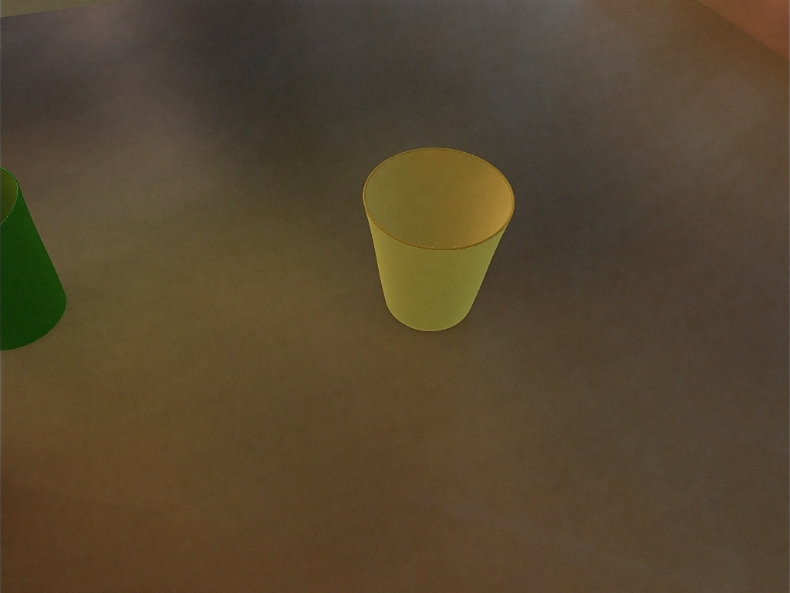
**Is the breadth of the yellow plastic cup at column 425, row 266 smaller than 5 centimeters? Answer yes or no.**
No.

